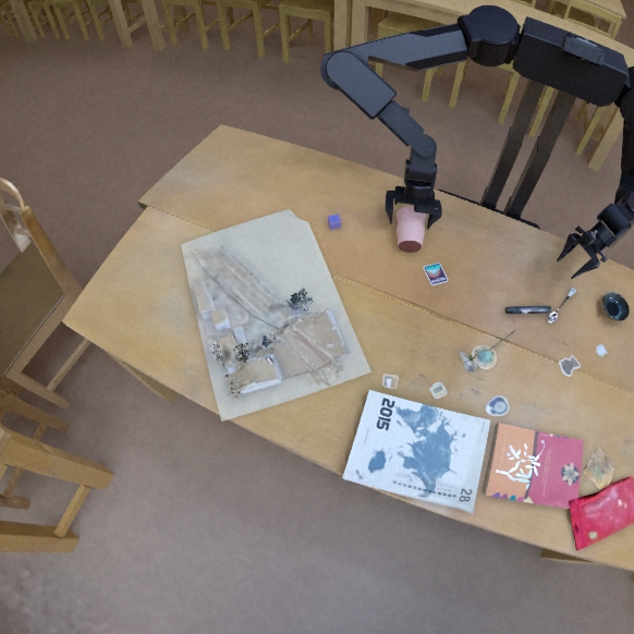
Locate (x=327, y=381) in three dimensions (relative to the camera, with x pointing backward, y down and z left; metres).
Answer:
(-0.963, 0.145, -0.023)

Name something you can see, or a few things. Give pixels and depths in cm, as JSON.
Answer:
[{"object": "pink cup", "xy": [413, 227], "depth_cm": 106.4}, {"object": "red pouch", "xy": [599, 523], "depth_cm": 76.7}, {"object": "white book", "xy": [441, 443], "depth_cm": 86.1}, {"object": "translucent sticker", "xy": [600, 465], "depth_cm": 83.4}]

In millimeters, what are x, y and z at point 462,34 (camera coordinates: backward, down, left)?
(-777, -624, -322)

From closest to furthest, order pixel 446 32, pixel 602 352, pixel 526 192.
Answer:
pixel 446 32
pixel 602 352
pixel 526 192

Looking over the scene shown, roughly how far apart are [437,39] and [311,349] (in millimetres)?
764

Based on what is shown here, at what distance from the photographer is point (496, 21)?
2.442ft

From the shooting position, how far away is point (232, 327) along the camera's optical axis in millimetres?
1022

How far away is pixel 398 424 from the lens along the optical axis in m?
0.89

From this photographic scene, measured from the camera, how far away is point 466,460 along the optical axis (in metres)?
0.84

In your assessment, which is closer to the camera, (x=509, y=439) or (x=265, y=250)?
(x=509, y=439)

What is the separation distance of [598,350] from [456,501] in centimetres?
55.7

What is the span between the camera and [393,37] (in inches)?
31.47

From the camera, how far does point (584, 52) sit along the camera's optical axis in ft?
2.08

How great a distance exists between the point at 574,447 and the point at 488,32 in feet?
3.15

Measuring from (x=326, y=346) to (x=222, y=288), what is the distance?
0.30 meters

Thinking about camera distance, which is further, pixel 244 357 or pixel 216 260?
pixel 216 260

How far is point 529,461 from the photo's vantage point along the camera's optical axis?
0.84 meters

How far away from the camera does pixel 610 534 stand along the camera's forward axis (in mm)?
751
